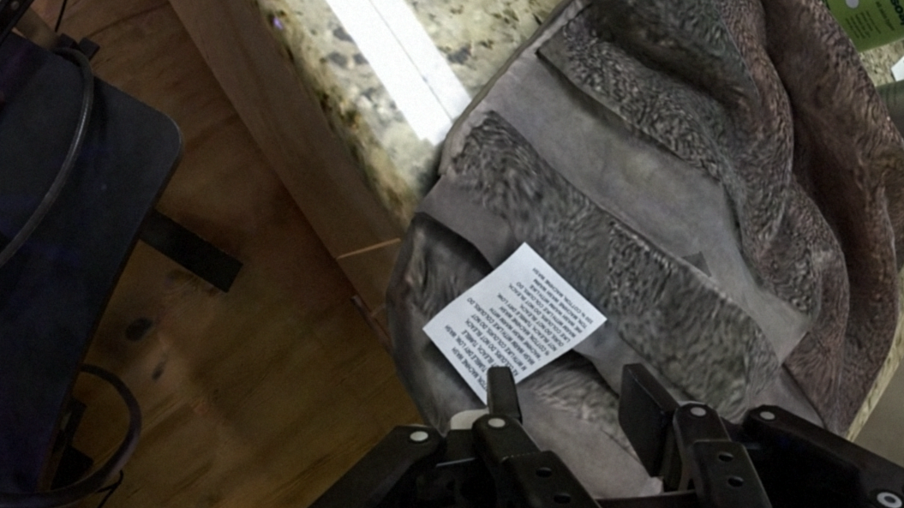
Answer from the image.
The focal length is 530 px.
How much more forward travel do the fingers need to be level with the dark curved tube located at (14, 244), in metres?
0.070 metres
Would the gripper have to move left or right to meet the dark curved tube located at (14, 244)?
Left
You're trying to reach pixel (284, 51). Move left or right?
Left
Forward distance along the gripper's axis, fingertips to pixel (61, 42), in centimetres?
17.6 centimetres
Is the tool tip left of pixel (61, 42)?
No
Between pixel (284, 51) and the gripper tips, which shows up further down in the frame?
The gripper tips
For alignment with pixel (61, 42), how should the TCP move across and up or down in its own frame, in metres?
0.339 metres left / 0.186 metres up
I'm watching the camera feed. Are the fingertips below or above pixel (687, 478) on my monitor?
Above
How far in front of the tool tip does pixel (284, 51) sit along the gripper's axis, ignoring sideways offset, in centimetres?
7.6 centimetres
